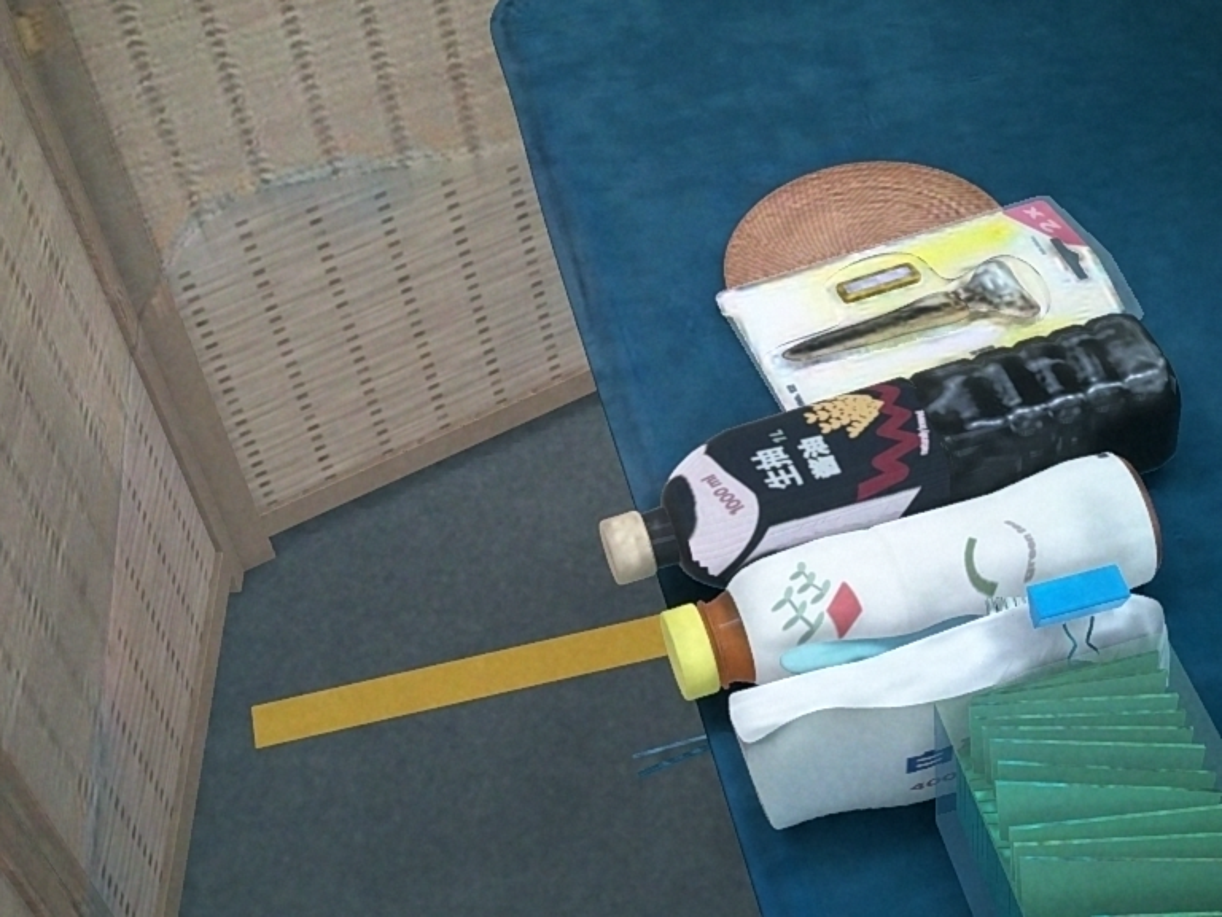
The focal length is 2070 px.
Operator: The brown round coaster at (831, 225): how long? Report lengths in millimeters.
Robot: 134
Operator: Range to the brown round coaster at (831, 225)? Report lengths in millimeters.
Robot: 1140
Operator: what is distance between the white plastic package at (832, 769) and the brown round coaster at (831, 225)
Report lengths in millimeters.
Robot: 378
